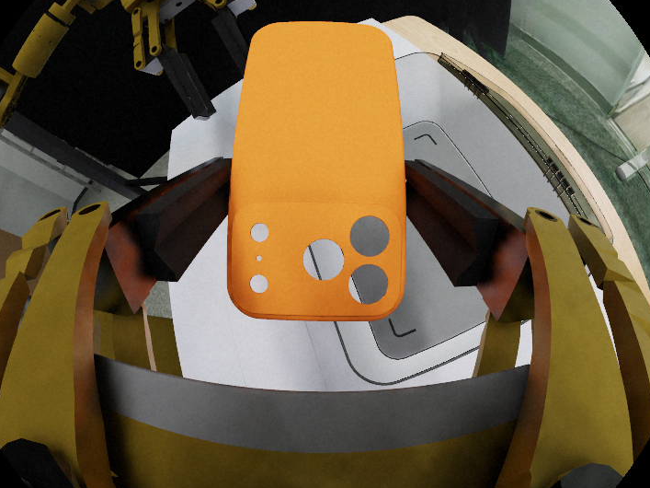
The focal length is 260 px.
What depth does the camera see the orange phone case at [285, 176] at (cm)? Roughly is fine. Don't use digits.
Ten centimetres.
What depth does the camera see the point at [343, 113] at (cm)? Roughly is fine. Don't use digits.
Ten centimetres.
What depth does the camera see the point at [375, 9] at (cm)? Roughly is fine. Don't use digits.
Ninety-two centimetres.
What depth does the camera see the point at [541, 103] at (cm)? Roughly is fine. Don't use digits.
Eighty-two centimetres.
What depth does the camera see the point at [325, 36] at (cm)? Roughly is fine. Don't use digits.
Eleven centimetres.
What depth does the camera see the point at [422, 27] at (cm)? Roughly is fine. Don't use digits.
Thirty-six centimetres.
I'd like the distance from the camera to the point at [319, 300]. (Unit: cm) Roughly is fine. Don't use digits.
Ten centimetres.
